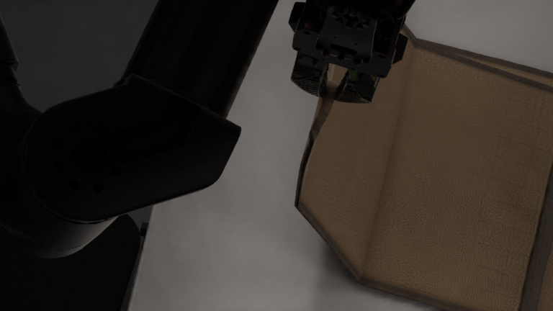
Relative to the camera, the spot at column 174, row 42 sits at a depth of 1.2 meters.
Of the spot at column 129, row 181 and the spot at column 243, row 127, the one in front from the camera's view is the spot at column 129, row 181.
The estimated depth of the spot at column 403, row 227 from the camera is 1.7 meters.
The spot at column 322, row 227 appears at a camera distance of 1.6 meters.
